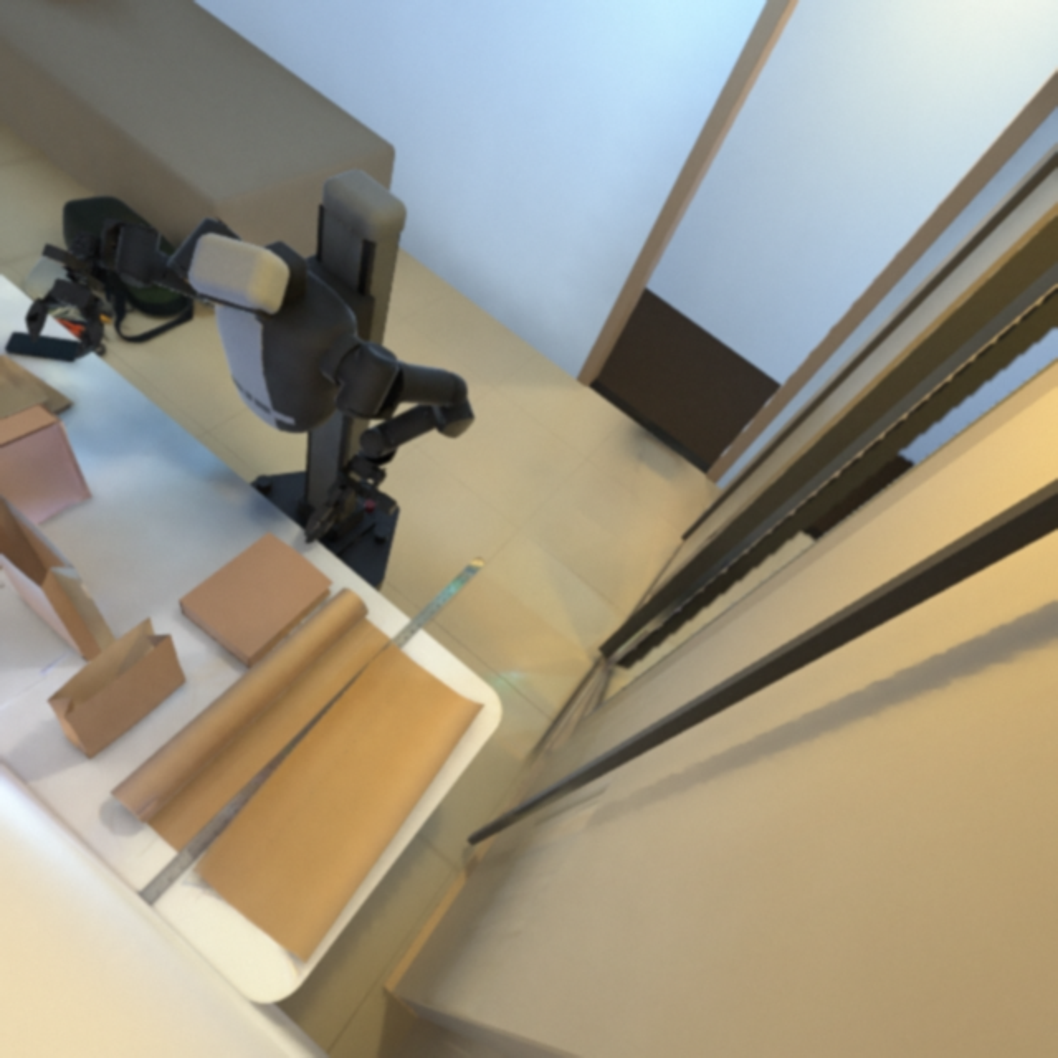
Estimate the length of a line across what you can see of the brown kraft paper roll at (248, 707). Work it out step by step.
True span ~ 17.8 cm
Opposite edges: (228, 687), (285, 745)
Span in the image = sqrt((285 - 228)**2 + (745 - 687)**2) = 81 px
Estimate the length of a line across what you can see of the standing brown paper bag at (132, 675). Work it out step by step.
True span ~ 27.6 cm
Opposite edges: (64, 732), (173, 643)
Span in the image = sqrt((173 - 64)**2 + (732 - 643)**2) = 141 px
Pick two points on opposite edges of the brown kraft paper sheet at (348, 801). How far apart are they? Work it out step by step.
True span ~ 28.1 cm
Opposite edges: (285, 758), (395, 834)
Span in the image = sqrt((395 - 285)**2 + (834 - 758)**2) = 134 px
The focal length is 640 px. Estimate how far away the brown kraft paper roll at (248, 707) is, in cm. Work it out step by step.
Distance = focal length * true span / span in the image = 640 * 17.8 / 81 = 140.6 cm
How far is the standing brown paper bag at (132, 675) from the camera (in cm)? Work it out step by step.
Distance = focal length * true span / span in the image = 640 * 27.6 / 141 = 125.3 cm
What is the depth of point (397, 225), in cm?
131.4
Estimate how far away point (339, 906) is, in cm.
125.0
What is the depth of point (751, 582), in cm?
155.1
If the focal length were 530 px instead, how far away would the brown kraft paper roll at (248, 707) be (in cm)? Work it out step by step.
Distance = focal length * true span / span in the image = 530 * 17.8 / 81 = 116.5 cm
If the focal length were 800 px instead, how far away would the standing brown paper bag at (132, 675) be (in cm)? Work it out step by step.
Distance = focal length * true span / span in the image = 800 * 27.6 / 141 = 156.6 cm
